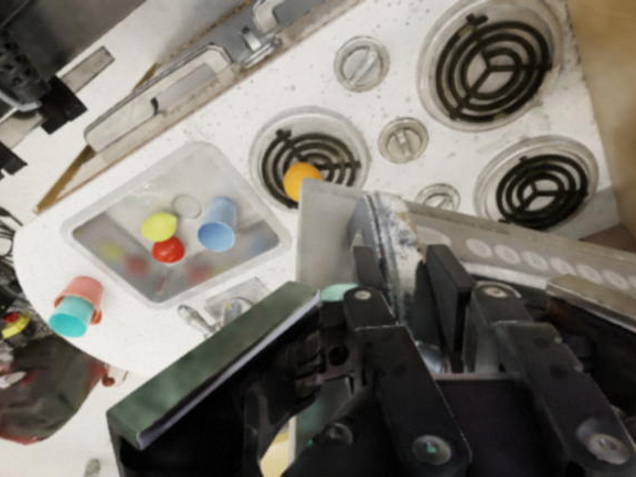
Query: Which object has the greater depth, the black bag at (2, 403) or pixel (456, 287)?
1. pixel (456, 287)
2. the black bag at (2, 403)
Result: 2.
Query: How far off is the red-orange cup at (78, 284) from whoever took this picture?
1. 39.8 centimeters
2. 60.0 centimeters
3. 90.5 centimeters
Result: 2.
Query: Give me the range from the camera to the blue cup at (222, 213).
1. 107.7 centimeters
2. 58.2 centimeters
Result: 2.
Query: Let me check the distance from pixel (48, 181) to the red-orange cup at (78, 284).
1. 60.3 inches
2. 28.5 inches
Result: 2.
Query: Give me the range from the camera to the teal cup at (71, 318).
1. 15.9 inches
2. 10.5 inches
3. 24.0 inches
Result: 3.
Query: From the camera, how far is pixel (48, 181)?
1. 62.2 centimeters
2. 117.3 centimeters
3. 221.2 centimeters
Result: 2.
